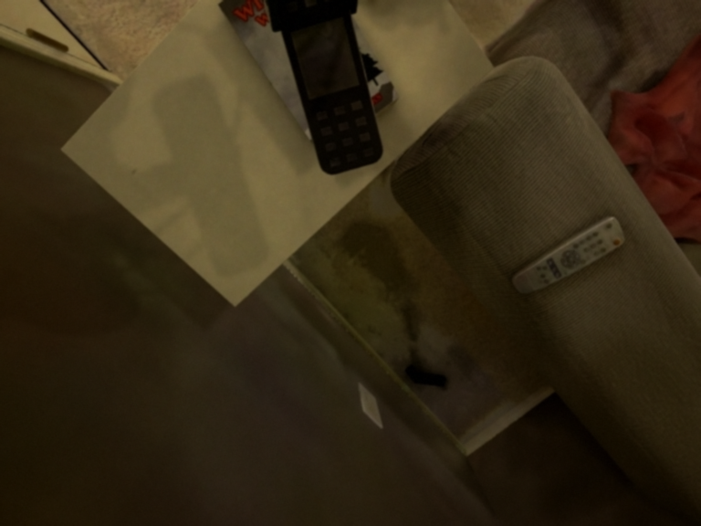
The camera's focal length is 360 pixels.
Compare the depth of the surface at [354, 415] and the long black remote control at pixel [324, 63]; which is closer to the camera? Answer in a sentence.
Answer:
The long black remote control at pixel [324, 63] is the nearer one.
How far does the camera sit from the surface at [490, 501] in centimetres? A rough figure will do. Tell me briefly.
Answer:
Somewhere near 123 centimetres.
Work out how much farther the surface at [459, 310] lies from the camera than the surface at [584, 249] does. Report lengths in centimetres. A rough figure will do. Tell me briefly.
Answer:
by 78 centimetres
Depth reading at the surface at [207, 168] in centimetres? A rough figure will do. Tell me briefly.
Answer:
42 centimetres.
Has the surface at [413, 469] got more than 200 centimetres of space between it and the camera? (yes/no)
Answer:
no
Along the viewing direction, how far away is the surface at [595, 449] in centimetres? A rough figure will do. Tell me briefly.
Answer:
Depth: 113 centimetres.
